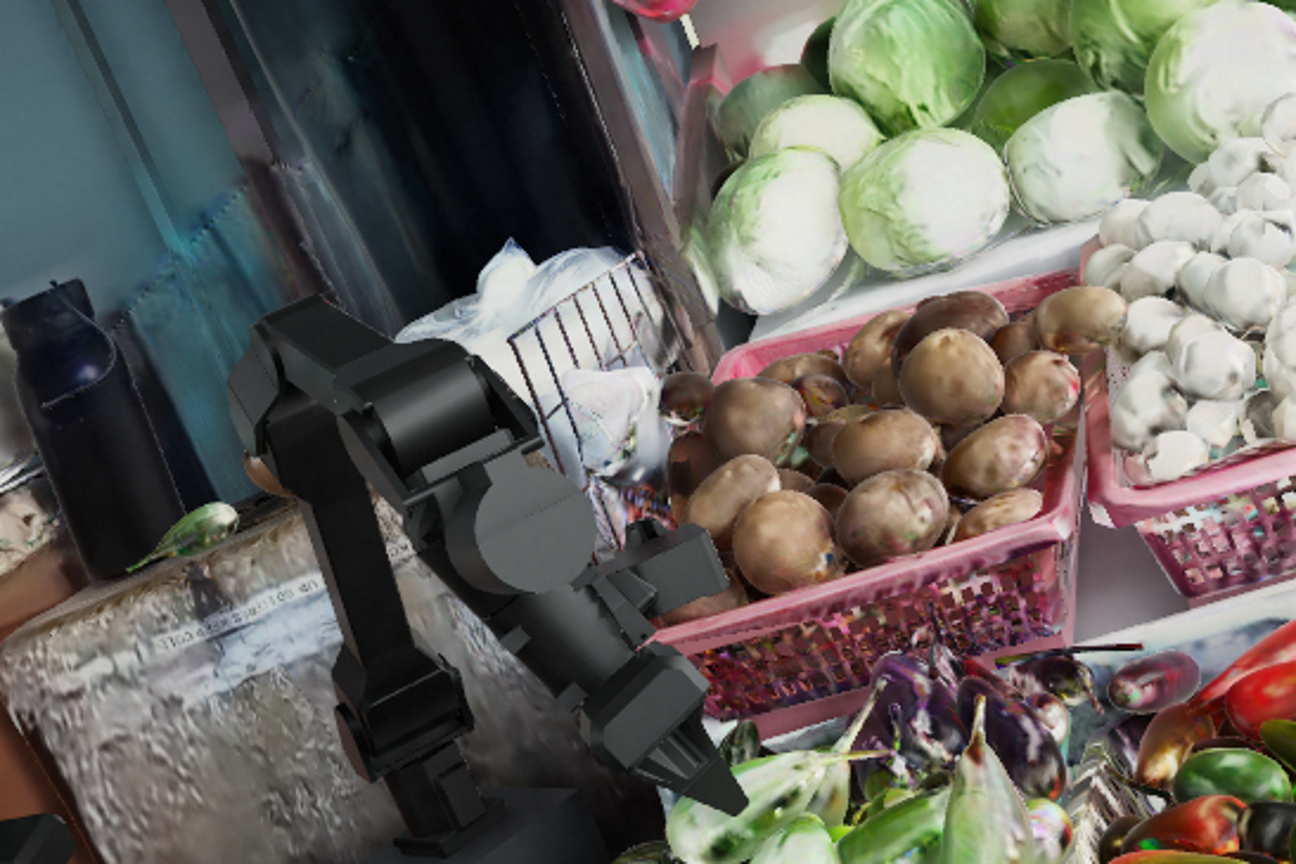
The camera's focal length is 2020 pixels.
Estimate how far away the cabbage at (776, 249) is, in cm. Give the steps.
True span ~ 13.8 cm
Edge pixels: (773, 151), (779, 311)
Span in pixels = sqrt((779 - 773)**2 + (311 - 151)**2) = 160 px
Depth = focal length * true span / span in pixels = 2020 * 13.8 / 160 = 174.2 cm
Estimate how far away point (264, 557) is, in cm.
158.7
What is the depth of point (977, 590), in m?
1.228
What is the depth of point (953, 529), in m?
1.232
